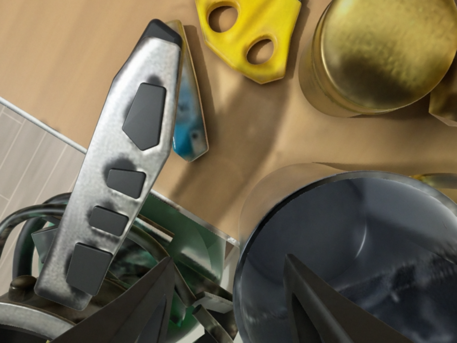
Prompt: What's the move from fingertips to the pot located at 111,162, per gripper axis? [centimetres] Answer in a sentence.
Response: In the end effector's own frame, reaching the pot located at 111,162 takes a move of 5.7 cm to the left, 3.7 cm up and 3.1 cm forward.

Prompt: how do i move the hand so it points straight at the yellow scissors located at 276,19, left/right and up/down
[centimetres] Answer in a sentence.
Response: For the TCP to aim directly at the yellow scissors located at 276,19, the required in-plane correction is 3.0 cm to the right and 10.7 cm up.

Prompt: Is the gripper pointing at point 126,181 tightly enough, meaning within 4 cm? Return a boolean.
Response: false

Prompt: Horizontal alignment with point 456,144 requires moving which way, left or right? Answer in a sentence.
Response: Point 456,144 lies to the gripper's right.

